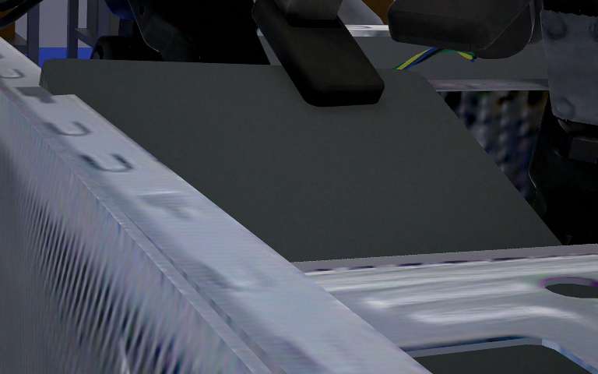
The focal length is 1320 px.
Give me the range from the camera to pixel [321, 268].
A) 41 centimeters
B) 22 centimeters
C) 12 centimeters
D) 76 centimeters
B
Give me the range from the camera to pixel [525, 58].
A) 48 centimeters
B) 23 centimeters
A
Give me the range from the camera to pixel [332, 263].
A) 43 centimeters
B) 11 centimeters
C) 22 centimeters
C
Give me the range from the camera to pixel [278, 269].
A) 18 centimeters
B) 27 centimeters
A
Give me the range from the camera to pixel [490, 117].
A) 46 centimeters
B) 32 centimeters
A
